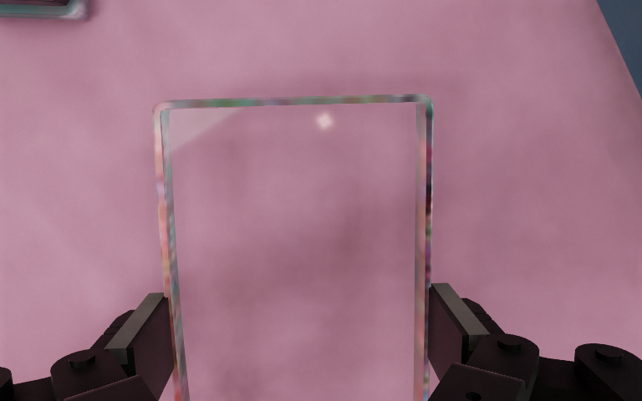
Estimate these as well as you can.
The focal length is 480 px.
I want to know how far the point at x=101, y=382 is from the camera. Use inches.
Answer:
3.7
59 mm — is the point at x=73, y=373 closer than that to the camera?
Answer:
no
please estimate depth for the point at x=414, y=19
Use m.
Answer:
0.158
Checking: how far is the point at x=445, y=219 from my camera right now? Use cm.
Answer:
17.2
